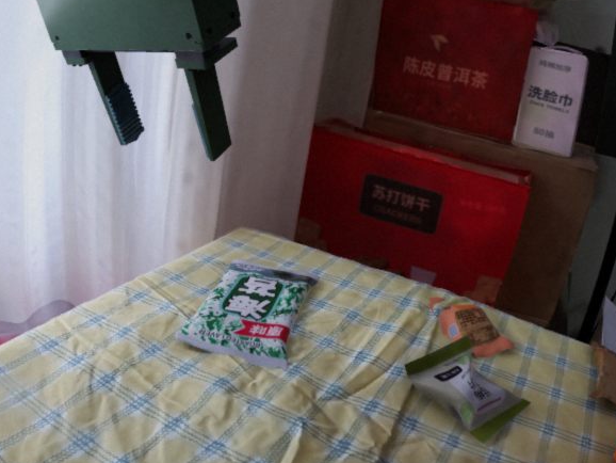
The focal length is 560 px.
**How far into the scene is the green white snack packet @ column 481, row 414, counting from the camera? Roughly is fine.**
~35 cm

**From the camera, how far is the point at column 488, row 275? Roughly is fine.**
~76 cm

**I'd like to know how much farther the red tea package @ column 420, row 79 is than the green seaweed packet @ column 249, row 324 from where the camera is. Roughly is fine.**
~41 cm

**Tell me how far it is between the orange snack packet @ column 463, row 315 and the red tea package @ column 420, row 79. Roughly is fine.**
~47 cm

**Tell me the distance between the green white snack packet @ column 481, row 414 and the green seaweed packet @ column 249, row 324. Roughly is fine.**
~18 cm

**Tell me how far into the scene the point at column 454, row 238 sits, measured from the camera. Roughly is fine.**
~76 cm

**How far into the scene is the point at column 109, row 11, counting from the camera? Roughly is fine.**
~34 cm

**Depth check: which is nearer the camera, the orange snack packet @ column 463, row 315 or the point at column 285, row 57?**
the orange snack packet @ column 463, row 315

